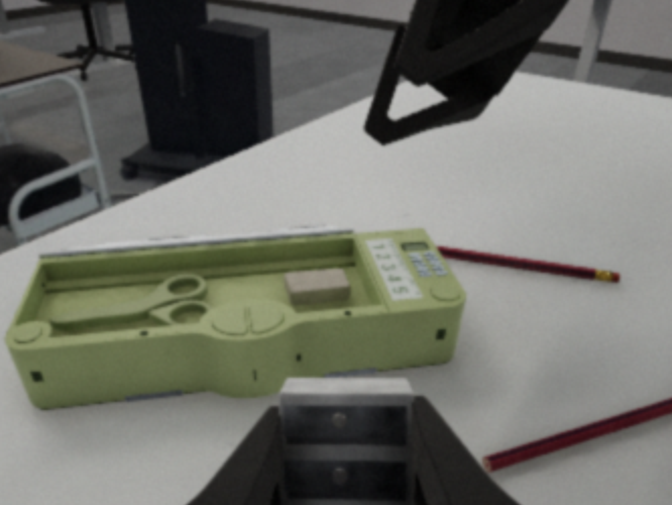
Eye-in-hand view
depth of the green scissors
around 0.327 m
The eraser within 0.5 m of the fingers' ends?
yes
which way to nudge the arm for the red pencil near column 632, row 415, left or right
right
